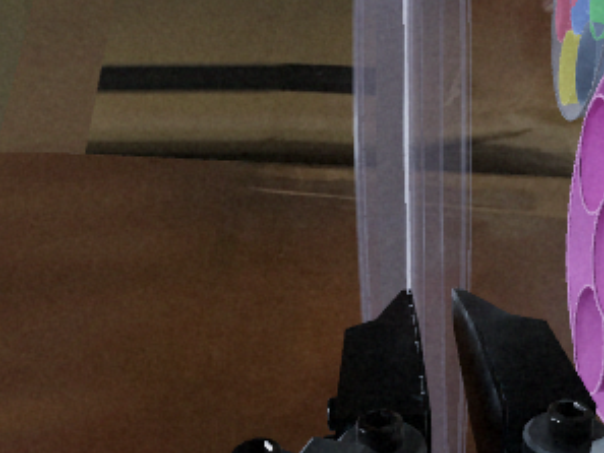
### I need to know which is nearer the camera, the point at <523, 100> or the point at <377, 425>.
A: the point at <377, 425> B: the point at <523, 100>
A: the point at <377, 425>

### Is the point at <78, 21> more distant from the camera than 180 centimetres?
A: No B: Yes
A: No

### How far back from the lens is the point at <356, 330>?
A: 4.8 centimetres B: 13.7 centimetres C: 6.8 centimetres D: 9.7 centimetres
D: 9.7 centimetres

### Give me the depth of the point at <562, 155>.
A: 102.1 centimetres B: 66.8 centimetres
B: 66.8 centimetres

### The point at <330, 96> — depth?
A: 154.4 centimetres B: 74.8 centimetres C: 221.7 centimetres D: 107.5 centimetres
B: 74.8 centimetres

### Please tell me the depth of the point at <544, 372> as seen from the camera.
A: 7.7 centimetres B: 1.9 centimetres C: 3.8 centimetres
A: 7.7 centimetres

